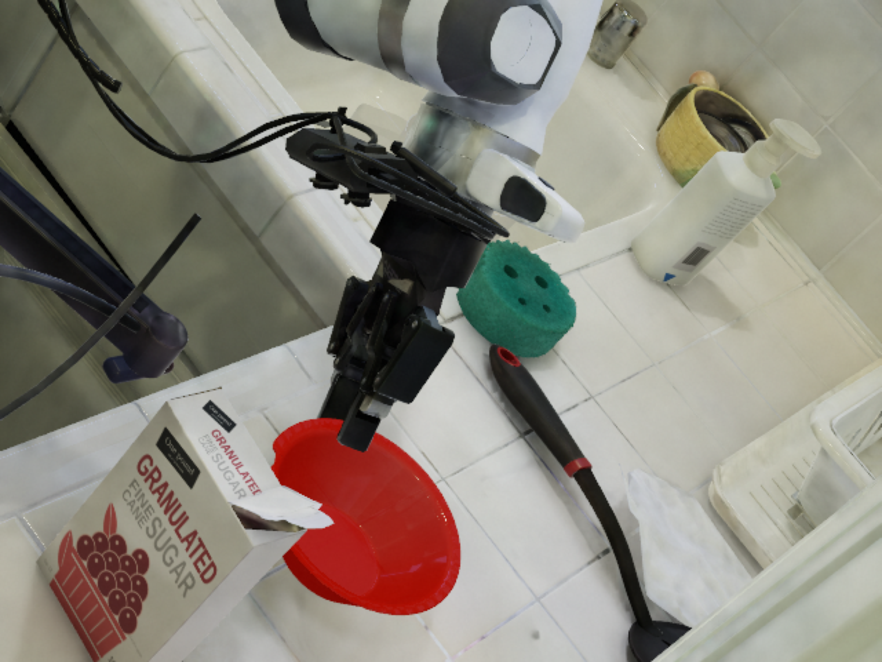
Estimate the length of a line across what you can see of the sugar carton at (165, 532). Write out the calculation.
Real span ≈ 10.1 cm
Edges: (110, 471), (233, 608)
Span in the image = √((233 - 110)² + (608 - 471)²) = 184 px
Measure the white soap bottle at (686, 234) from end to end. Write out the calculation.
Real span ≈ 14.0 cm
Edges: (646, 275), (750, 171)
Span in the image = √((750 - 646)² + (275 - 171)²) = 147 px
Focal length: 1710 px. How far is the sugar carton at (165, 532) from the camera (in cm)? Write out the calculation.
Distance from the camera = focal length · real span / span in the image = 1710 · 10.1 / 184 = 93.9 cm
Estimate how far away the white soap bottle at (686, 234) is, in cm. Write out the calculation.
Distance from the camera = focal length · real span / span in the image = 1710 · 14.0 / 147 = 162.9 cm
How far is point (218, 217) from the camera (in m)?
1.432
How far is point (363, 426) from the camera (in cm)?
113.5
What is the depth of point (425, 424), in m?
1.284
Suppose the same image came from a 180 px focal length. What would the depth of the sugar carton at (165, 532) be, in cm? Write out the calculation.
Distance from the camera = focal length · real span / span in the image = 180 · 10.1 / 184 = 9.9 cm
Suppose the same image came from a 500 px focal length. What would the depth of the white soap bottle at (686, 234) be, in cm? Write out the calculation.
Distance from the camera = focal length · real span / span in the image = 500 · 14.0 / 147 = 47.6 cm
